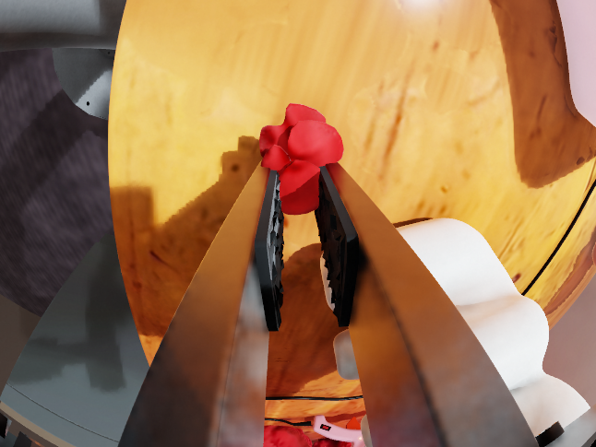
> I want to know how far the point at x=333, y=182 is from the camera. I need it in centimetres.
Roughly 6.3 centimetres
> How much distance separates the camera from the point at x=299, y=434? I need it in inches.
Roughly 13.3 inches
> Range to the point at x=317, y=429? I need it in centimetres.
Roughly 29.3 centimetres
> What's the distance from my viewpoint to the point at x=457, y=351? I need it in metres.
Roughly 0.019 metres
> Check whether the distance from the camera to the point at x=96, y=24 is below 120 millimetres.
No
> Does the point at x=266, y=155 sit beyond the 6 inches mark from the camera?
No
